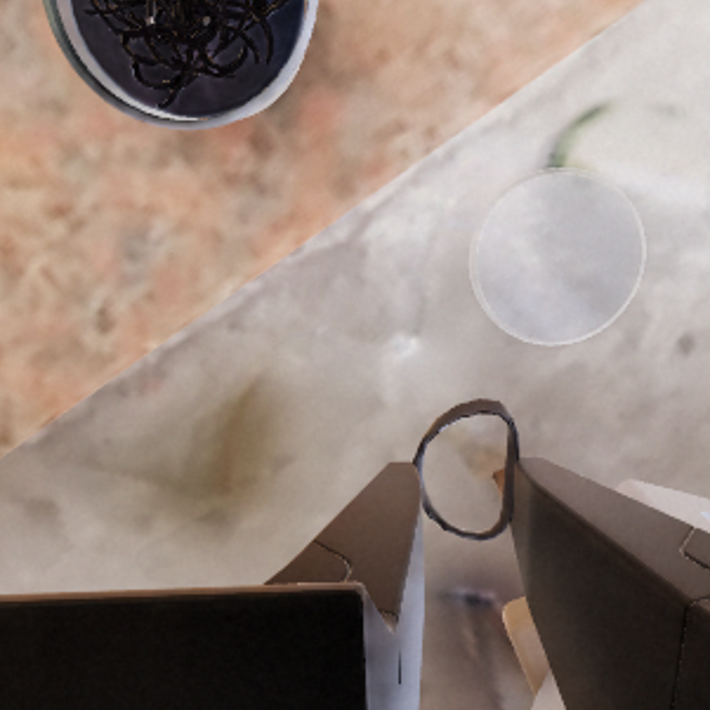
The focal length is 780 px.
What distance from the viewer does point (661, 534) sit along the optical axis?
0.077 meters

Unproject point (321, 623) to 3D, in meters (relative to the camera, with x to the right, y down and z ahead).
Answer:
(-0.002, 0.014, 0.039)

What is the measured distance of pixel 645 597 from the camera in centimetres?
6.8

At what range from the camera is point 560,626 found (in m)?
0.090

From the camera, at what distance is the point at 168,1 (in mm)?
234

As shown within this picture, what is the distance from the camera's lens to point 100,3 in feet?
0.780

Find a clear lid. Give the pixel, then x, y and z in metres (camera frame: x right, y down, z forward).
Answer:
(569, 281), at (0.102, -0.033, 0.371)

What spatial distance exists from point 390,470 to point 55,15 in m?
0.191

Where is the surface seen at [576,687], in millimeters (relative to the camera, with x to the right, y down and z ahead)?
(25, 39, 86)

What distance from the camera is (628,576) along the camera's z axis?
0.072 m

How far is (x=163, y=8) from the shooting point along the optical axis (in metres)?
0.231

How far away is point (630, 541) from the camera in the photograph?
75 millimetres

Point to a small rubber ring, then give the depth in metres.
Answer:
(480, 404), 0.106 metres

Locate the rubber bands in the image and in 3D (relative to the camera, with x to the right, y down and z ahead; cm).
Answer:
[206, 10], at (-4.3, -9.9, 23.7)
